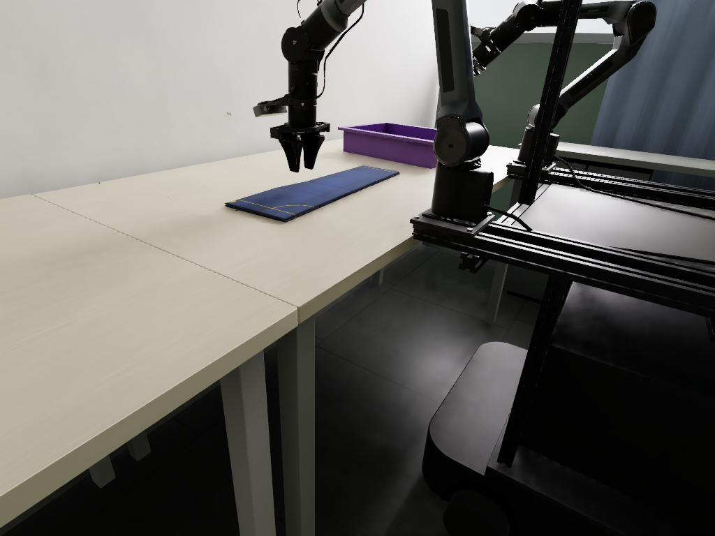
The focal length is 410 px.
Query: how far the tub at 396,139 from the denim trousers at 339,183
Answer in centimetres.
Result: 35 cm
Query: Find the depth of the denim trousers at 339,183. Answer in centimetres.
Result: 97 cm
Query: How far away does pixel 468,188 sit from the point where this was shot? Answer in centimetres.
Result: 66 cm
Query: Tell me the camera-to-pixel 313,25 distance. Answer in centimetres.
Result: 72 cm
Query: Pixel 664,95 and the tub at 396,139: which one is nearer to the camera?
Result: The tub at 396,139
